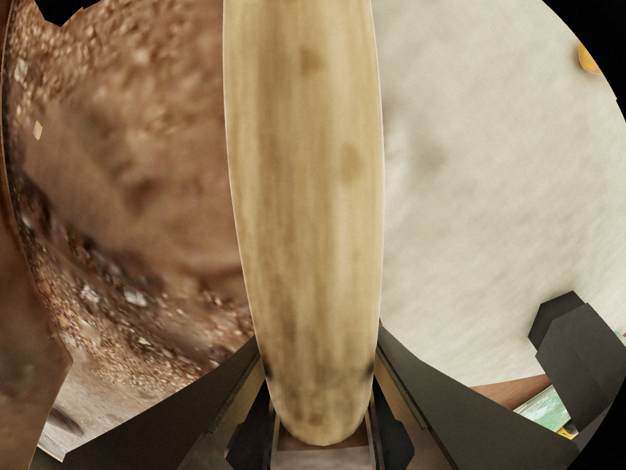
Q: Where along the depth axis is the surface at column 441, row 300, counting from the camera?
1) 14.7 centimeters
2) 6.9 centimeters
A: 1
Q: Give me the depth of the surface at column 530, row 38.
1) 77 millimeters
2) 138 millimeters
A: 1
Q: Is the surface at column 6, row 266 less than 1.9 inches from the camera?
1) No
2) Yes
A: 1
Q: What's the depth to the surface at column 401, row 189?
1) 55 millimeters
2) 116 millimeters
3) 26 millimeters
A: 2
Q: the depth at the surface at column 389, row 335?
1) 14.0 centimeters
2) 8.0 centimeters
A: 2
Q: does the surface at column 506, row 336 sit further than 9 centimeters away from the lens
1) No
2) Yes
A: 2
